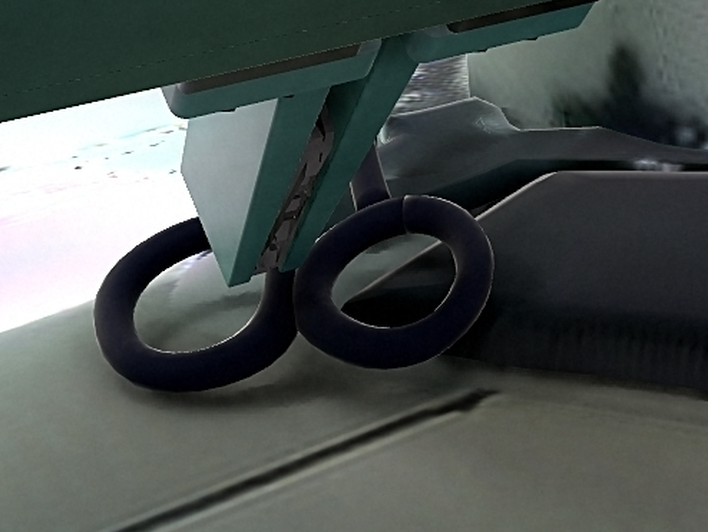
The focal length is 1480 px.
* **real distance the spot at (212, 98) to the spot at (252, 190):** 4.7 cm
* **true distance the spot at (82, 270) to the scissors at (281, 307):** 7.4 cm
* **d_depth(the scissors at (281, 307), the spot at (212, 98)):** 7.9 cm
